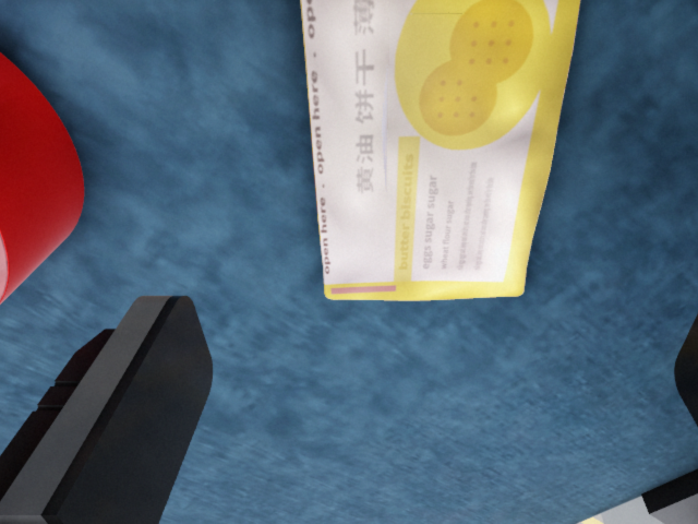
* **the spot at <67, 231> left-right relation to gripper:** left
* **fingertip plane to the spot at <338, 33> (mm):** 85
* **lens-to-spot at <344, 81> distance (mm):** 149
* **the spot at <67, 231> approach depth from the gripper tips (mm):** 91
